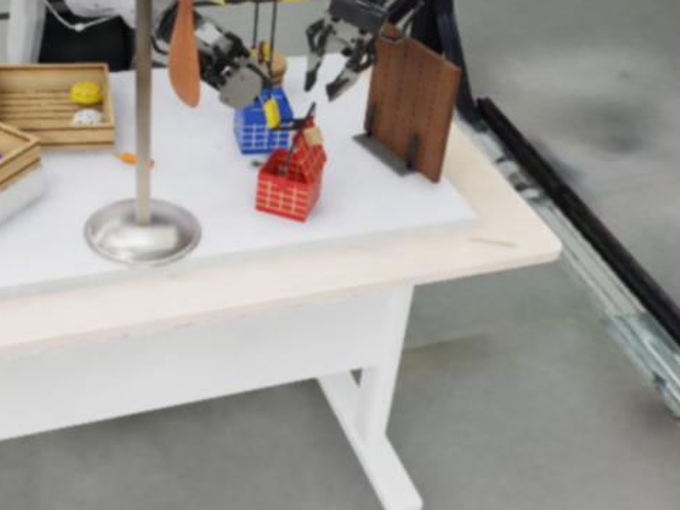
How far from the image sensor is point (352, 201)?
57.58 inches

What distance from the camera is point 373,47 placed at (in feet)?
4.40

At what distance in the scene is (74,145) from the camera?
58.01 inches

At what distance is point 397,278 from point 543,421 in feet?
2.73

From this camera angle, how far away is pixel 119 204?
4.548 feet

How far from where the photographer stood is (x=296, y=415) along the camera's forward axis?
6.616 ft

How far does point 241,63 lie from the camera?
1362 mm

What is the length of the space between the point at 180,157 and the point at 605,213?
59.21 inches

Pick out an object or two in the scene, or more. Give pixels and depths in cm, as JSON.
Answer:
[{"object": "white box", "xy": [24, 189], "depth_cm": 135.2}, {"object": "brown wooden paddle", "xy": [184, 33], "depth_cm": 121.4}, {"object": "steel stand", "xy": [153, 244], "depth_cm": 131.7}, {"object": "red basket", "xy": [292, 183], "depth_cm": 137.8}]

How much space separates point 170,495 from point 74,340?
26.92 inches

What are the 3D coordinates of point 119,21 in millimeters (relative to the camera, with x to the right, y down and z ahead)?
(-423, -448, 1996)

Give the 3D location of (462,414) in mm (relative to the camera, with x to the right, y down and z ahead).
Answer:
(239, 310, 2070)

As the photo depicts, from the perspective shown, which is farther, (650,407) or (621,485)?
(650,407)

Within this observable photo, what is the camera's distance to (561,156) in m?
2.91

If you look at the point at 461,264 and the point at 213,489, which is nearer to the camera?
the point at 461,264

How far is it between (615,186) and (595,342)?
667mm

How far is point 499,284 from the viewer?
7.926 ft

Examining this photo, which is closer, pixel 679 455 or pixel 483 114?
pixel 679 455
